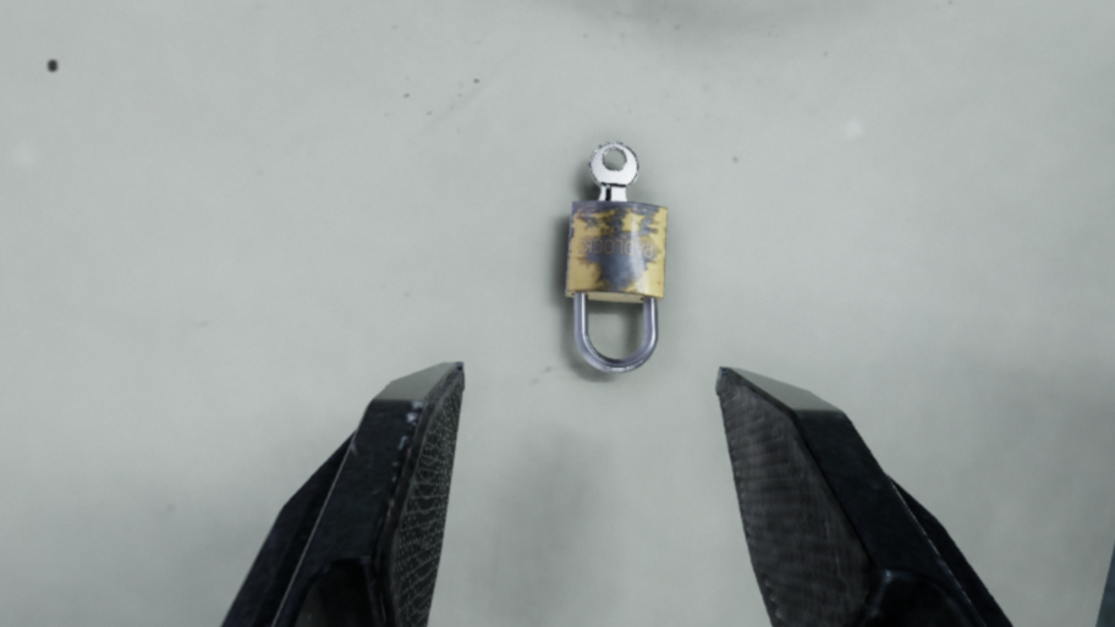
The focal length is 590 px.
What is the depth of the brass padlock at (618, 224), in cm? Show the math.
Actual size ≈ 6.0 cm
Opposite edges: (609, 372), (624, 144)
Size in pixels = √((624 − 609)² + (372 − 144)²) = 228 px
Distance from the camera = focal length × actual size / size in pixels = 590 × 6.0 / 228 = 15.5 cm
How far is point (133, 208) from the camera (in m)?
0.153
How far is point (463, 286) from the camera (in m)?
0.155
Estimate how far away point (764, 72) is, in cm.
17.0
